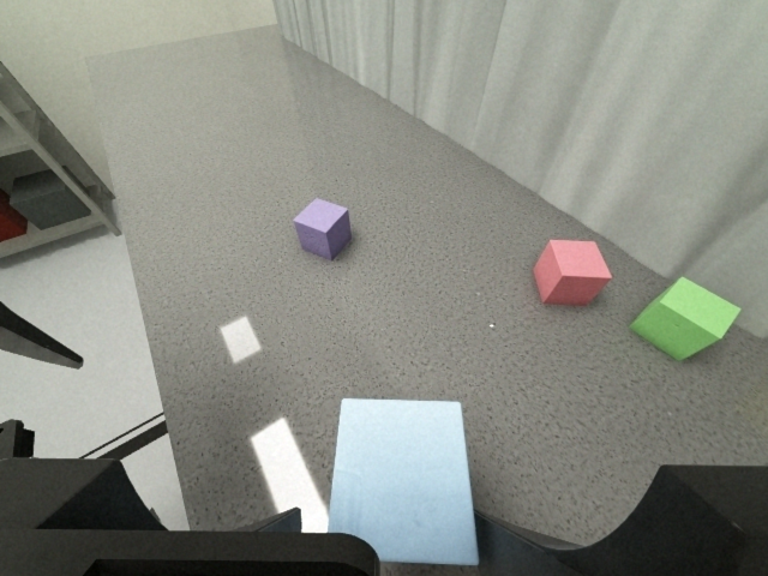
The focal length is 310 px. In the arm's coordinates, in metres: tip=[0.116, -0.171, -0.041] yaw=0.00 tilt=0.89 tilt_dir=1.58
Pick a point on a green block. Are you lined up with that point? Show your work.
Green block: pixel (699, 311)
Going straight down, the gripper lands at: (385, 517)
Offset right in the image ~ 0.309 m
Offset up in the image ~ 0.165 m
Image right, in the arm's axes = (cos(yaw), sin(yaw)) = (cos(0.00), sin(0.00)) = (1.000, 0.000)
Image up, in the arm's axes = (-sin(yaw), cos(yaw)) = (0.000, 1.000)
Move = offset right * image right + offset up * image up = 0.309 * (1.000, 0.000) + 0.165 * (0.000, 1.000) = (0.309, 0.165) m
Target = tip + move = (0.116, -0.171) + (0.309, 0.165) = (0.425, -0.006) m
Distance to move = sqrt(0.309**2 + 0.165**2) = 0.350 m
Lined up (within 0.02 m)? 0.350 >= 0.02, so no
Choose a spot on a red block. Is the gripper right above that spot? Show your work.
Red block: pixel (558, 281)
Going straight down, the gripper lands at: (385, 517)
Offset right in the image ~ 0.190 m
Offset up in the image ~ 0.210 m
Image right, in the arm's axes = (cos(yaw), sin(yaw)) = (cos(0.00), sin(0.00)) = (1.000, 0.000)
Image up, in the arm's axes = (-sin(yaw), cos(yaw)) = (0.000, 1.000)
Move = offset right * image right + offset up * image up = 0.190 * (1.000, 0.000) + 0.210 * (0.000, 1.000) = (0.190, 0.210) m
Target = tip + move = (0.116, -0.171) + (0.190, 0.210) = (0.306, 0.039) m
Distance to move = sqrt(0.190**2 + 0.210**2) = 0.283 m
Lined up (within 0.02 m)? 0.283 >= 0.02, so no
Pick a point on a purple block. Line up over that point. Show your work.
Purple block: pixel (327, 235)
Going straight down, the gripper lands at: (385, 517)
Offset right in the image ~ -0.075 m
Offset up in the image ~ 0.282 m
Image right, in the arm's axes = (cos(yaw), sin(yaw)) = (cos(0.00), sin(0.00)) = (1.000, 0.000)
Image up, in the arm's axes = (-sin(yaw), cos(yaw)) = (0.000, 1.000)
Move = offset right * image right + offset up * image up = -0.075 * (1.000, 0.000) + 0.282 * (0.000, 1.000) = (-0.075, 0.282) m
Target = tip + move = (0.116, -0.171) + (-0.075, 0.282) = (0.041, 0.111) m
Distance to move = sqrt((-0.075)**2 + 0.282**2) = 0.292 m
Lined up to begin with (within 0.02 m)? 0.292 >= 0.02, so no
